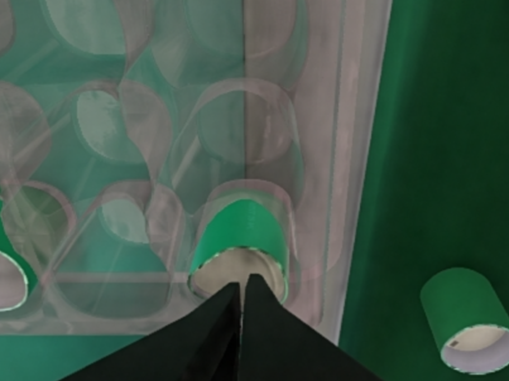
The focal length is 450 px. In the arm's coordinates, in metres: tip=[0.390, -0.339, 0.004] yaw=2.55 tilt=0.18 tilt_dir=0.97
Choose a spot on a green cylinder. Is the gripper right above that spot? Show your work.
Green cylinder: pixel (464, 321)
Where the gripper would land: (248, 271)
Error right in the image: about 0.079 m
Error up in the image: about -0.039 m
Image right, in the arm's axes = (cos(yaw), sin(yaw)) = (cos(2.55), sin(2.55)) = (-0.830, 0.558)
Image up, in the arm's axes = (-sin(yaw), cos(yaw)) = (-0.558, -0.830)
Move = error right * image right + error up * image up = 0.079 * (-0.830, 0.558) + (-0.039) * (-0.558, -0.830) = (-0.044, 0.076) m
Target = tip + move = (0.390, -0.339) + (-0.044, 0.076) = (0.346, -0.263) m
Length of the move = sqrt((-0.044)^2 + 0.076^2) = 0.088 m
Lined up (within 0.02 m)? 0.088 >= 0.02, so no
